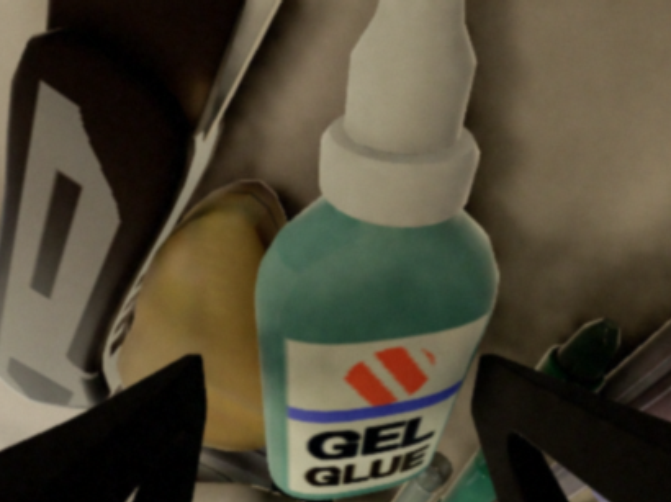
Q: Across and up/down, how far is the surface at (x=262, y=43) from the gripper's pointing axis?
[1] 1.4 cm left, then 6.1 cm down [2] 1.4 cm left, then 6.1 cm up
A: [2]
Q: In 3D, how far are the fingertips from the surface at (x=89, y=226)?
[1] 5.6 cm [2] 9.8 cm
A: [1]
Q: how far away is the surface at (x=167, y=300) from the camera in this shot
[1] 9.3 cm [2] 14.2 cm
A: [1]
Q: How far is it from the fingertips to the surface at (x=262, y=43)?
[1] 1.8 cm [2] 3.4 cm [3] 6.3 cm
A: [3]
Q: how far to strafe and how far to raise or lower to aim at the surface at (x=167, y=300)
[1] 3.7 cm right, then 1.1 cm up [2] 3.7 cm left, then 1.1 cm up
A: [2]
